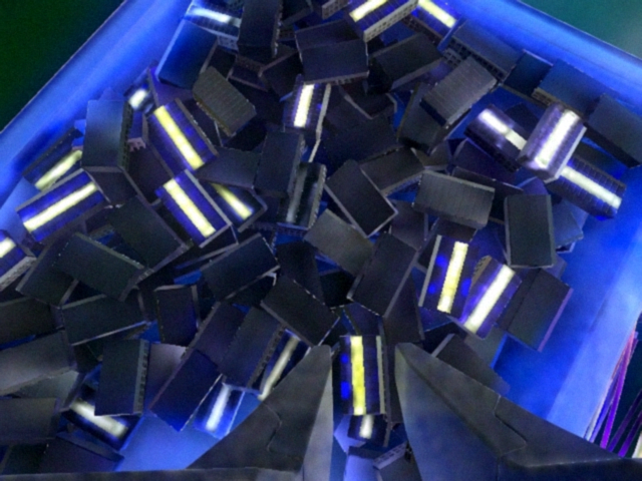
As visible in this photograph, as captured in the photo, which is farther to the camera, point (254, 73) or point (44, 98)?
point (254, 73)

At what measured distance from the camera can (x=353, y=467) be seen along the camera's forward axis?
11.5 centimetres

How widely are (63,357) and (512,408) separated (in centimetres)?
11.8

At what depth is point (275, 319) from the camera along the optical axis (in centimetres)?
12.1

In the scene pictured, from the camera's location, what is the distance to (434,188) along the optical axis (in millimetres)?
120

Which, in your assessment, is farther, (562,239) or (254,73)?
(254,73)

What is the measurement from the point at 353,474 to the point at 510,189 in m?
0.10

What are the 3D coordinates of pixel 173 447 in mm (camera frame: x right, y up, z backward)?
(-46, -65, -126)

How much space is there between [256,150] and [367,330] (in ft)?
0.23

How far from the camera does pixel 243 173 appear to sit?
12.6 centimetres

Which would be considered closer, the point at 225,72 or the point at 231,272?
the point at 231,272

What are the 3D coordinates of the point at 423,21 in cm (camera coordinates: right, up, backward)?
(3.4, 7.3, -13.3)

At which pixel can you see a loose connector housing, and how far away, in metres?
[354, 374], 0.114 metres

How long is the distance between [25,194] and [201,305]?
6.2 cm

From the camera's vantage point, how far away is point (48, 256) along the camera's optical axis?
0.12m

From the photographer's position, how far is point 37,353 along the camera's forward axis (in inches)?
4.58

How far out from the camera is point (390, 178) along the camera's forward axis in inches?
5.02

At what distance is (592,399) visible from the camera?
0.10 m
